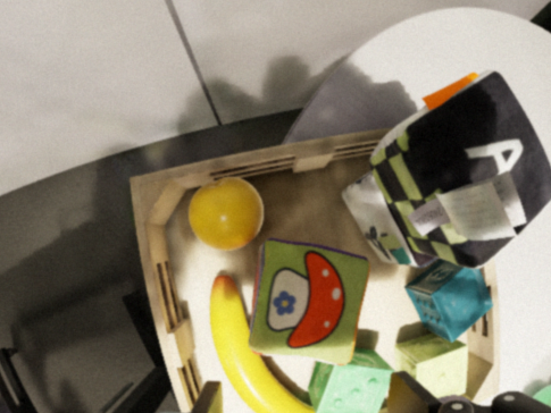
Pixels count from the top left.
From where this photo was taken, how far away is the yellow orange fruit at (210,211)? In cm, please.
approximately 21.8 cm
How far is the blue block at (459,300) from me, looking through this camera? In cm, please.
approximately 21.7 cm
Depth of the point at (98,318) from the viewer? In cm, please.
approximately 97.3 cm
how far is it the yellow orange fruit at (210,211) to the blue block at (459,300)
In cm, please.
approximately 21.9 cm
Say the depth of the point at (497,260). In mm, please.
approximately 278 mm
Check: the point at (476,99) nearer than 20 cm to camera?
yes
